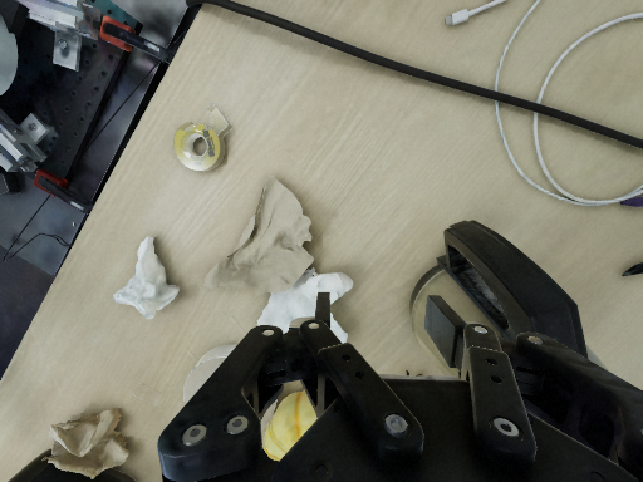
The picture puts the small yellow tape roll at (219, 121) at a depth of 32.1 centimetres.
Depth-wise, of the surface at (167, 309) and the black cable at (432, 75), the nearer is the black cable at (432, 75).
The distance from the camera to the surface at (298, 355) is 11.3 centimetres.
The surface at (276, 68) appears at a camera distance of 32.0 centimetres.
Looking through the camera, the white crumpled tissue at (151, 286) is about 35.1 centimetres away.
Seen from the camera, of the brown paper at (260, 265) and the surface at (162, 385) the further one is the surface at (162, 385).
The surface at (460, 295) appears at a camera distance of 28.1 centimetres.
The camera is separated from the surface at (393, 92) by 31.8 centimetres.
